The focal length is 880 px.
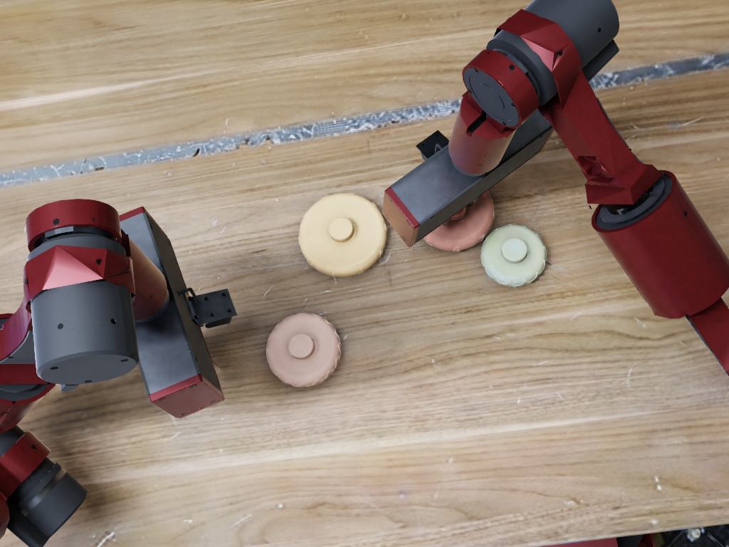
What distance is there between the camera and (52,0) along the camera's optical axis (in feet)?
3.542

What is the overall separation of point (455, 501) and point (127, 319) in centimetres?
42.7

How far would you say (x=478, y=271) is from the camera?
91.1 cm

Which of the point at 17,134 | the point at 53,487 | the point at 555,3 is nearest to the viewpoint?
the point at 555,3

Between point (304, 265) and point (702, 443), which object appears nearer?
point (702, 443)

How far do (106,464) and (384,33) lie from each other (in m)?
0.567

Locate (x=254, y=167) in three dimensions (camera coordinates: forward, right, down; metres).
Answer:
(0.976, -0.123, -0.118)

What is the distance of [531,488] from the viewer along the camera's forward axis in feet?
2.734

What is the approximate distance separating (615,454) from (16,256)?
66.5 centimetres

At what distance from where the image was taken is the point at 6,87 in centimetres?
104.3

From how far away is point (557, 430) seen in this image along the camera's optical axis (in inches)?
33.44

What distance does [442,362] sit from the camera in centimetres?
88.2

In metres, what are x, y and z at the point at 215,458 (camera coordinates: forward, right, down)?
(0.871, -0.148, 0.184)

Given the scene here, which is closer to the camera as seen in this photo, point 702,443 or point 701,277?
point 701,277

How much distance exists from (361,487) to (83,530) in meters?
0.276

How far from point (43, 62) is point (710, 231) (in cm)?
78.4

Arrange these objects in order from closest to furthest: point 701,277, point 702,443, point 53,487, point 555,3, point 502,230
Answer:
point 555,3, point 701,277, point 53,487, point 702,443, point 502,230

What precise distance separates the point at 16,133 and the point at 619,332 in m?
0.711

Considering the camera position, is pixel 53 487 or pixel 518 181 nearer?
pixel 53 487

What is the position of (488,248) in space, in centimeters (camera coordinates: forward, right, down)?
(90.0, 12.7, -2.6)

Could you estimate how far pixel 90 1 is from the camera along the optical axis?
107.4cm

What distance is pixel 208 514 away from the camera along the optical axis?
0.853 metres

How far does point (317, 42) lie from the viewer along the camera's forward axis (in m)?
1.023
